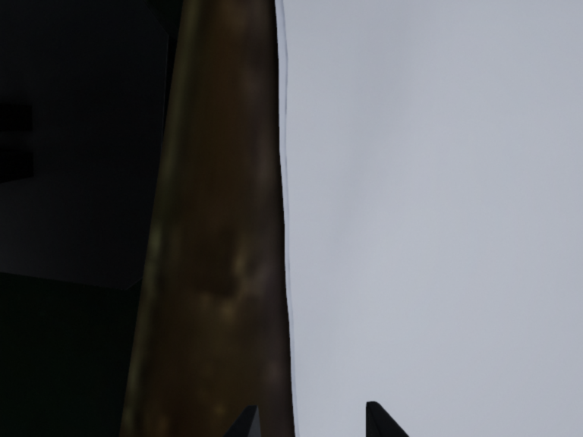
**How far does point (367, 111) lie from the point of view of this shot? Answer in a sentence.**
Along the camera's viewing axis, point (367, 111) is 13.4 cm out.

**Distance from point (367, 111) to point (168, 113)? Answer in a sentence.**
Going straight from point (168, 113) to point (367, 111) covers 7.7 cm.

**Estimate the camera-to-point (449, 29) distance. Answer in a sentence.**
The depth of point (449, 29) is 12.7 cm.

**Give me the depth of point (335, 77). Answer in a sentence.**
Along the camera's viewing axis, point (335, 77) is 13.1 cm out.

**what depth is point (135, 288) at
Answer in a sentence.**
Relative to the camera, point (135, 288) sits at a depth of 109.1 cm.

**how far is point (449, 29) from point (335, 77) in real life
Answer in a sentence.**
The vector from point (335, 77) to point (449, 29) has a length of 4.3 cm.

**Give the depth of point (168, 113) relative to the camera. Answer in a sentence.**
Point (168, 113) sits 14.3 cm from the camera.

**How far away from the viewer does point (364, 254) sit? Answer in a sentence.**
Point (364, 254) lies at roughly 14.8 cm from the camera.

